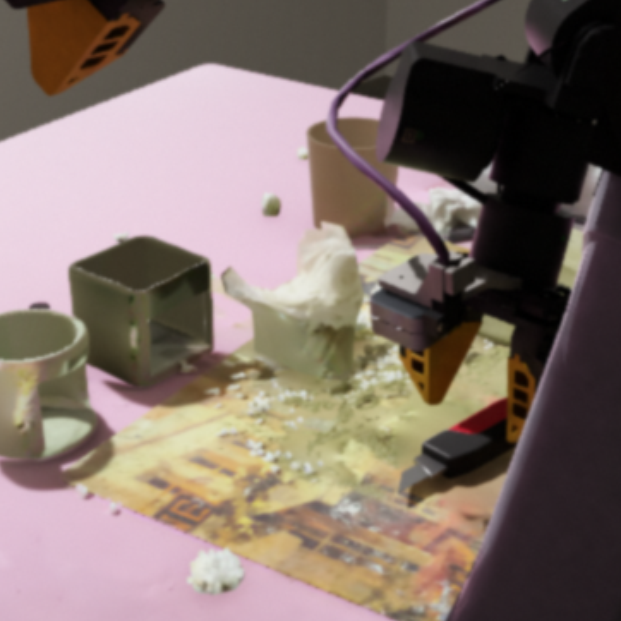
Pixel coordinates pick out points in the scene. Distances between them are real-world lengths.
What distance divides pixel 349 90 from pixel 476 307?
16.0 cm

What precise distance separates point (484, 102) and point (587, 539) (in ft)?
1.397

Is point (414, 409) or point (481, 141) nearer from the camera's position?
point (481, 141)

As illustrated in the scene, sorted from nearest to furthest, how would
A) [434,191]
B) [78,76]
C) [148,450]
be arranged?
[78,76]
[148,450]
[434,191]

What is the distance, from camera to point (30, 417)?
822 millimetres

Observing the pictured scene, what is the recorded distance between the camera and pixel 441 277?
72.2cm

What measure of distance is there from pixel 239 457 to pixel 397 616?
180 millimetres

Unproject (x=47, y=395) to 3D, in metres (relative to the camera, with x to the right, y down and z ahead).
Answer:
(-0.179, 0.058, 0.895)

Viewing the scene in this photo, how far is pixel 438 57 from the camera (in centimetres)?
75.0

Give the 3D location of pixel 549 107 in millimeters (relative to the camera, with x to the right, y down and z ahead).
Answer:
(142, -121, 772)

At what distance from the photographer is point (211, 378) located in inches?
36.49

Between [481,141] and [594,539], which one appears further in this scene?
[481,141]

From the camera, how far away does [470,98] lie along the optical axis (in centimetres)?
75.4

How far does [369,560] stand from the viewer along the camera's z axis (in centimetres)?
74.3

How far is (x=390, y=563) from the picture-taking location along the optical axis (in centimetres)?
74.0

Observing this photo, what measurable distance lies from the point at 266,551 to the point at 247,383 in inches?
7.55

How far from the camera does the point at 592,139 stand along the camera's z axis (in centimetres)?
31.7
